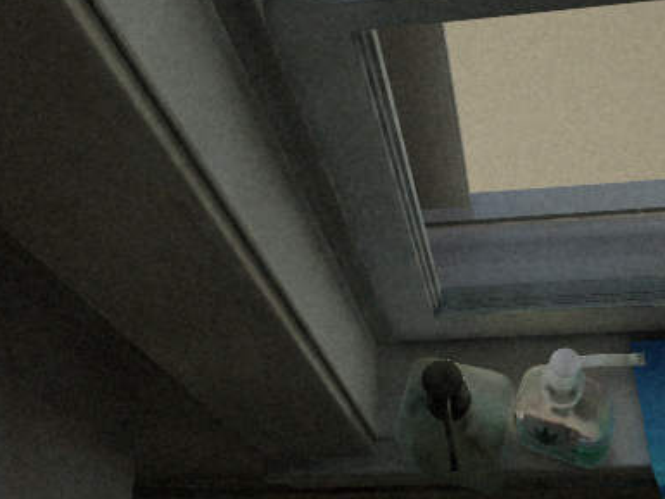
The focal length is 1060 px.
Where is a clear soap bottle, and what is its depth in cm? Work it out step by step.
Location: (563, 435)
Endpoints: (516, 402), (612, 429)
Apparent span = sqrt((612 - 516)^2 + (429 - 402)^2) = 100 px
True span ≈ 7.0 cm
Depth = focal length * true span / apparent span = 1060 * 7.0 / 100 = 74.2 cm
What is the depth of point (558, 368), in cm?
65.3
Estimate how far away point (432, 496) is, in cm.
101.1
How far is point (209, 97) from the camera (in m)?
0.425
